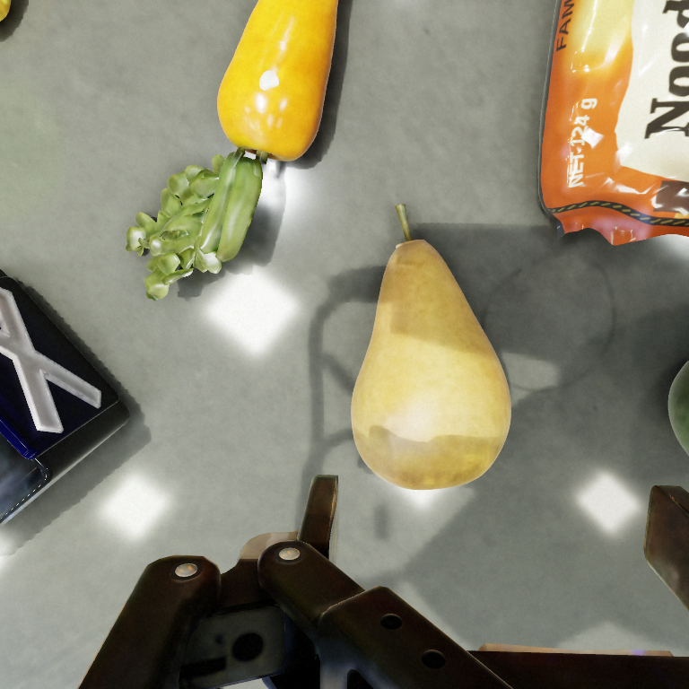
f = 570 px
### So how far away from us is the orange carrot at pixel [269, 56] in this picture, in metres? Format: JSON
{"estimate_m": 0.208}

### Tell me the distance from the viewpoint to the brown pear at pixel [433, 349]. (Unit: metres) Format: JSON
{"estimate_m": 0.212}

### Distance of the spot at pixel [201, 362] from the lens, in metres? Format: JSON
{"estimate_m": 0.271}

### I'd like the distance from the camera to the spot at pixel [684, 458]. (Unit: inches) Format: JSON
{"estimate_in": 10.7}

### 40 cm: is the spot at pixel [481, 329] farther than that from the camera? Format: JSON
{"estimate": false}

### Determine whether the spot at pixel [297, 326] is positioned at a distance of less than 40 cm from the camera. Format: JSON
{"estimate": true}

